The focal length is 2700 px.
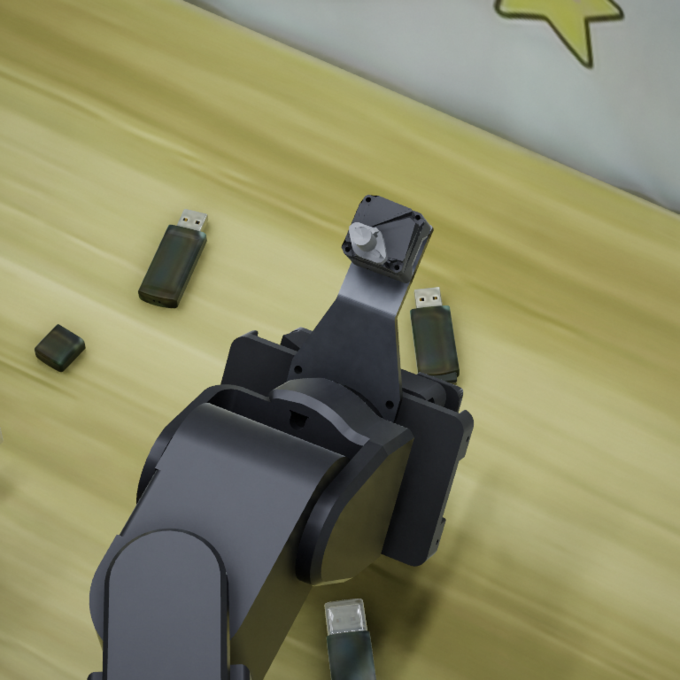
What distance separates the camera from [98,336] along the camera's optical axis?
1.245m

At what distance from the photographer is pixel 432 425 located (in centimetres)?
105.6

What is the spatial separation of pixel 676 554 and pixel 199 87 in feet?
1.134

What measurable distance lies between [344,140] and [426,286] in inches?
3.79

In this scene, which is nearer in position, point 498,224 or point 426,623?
point 426,623

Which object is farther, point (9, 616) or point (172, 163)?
point (172, 163)

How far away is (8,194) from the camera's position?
1.295m

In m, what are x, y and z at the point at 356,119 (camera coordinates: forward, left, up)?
(1.313, -0.008, 0.107)

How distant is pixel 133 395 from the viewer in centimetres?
122.5

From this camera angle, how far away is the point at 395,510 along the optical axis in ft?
3.508

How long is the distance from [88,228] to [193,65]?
11.1 cm

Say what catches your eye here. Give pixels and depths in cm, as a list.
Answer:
- black usb drive [437, 322]: 123.1 cm

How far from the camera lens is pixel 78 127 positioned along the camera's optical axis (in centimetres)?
131.8

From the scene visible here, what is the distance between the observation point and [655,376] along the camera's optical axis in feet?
4.000

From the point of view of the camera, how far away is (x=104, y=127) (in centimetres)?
131.6

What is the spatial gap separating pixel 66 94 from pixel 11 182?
0.195 feet

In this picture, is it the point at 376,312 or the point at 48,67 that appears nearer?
the point at 376,312

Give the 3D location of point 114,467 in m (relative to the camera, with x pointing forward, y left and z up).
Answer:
(1.203, 0.100, -0.057)
